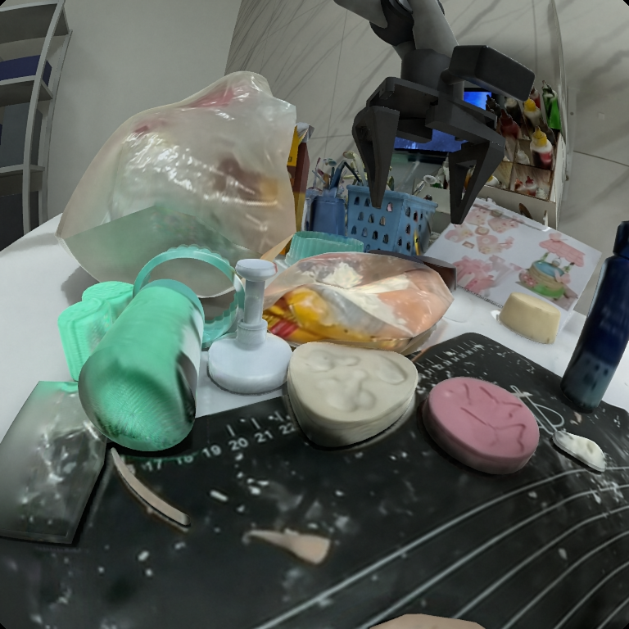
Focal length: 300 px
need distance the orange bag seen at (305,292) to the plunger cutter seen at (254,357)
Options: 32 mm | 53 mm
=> 53 mm
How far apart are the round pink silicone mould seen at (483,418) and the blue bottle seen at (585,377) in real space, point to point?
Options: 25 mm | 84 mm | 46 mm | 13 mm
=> 84 mm
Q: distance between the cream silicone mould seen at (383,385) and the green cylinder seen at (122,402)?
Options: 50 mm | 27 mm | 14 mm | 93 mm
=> 93 mm
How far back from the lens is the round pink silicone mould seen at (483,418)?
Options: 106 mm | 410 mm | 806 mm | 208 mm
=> 106 mm
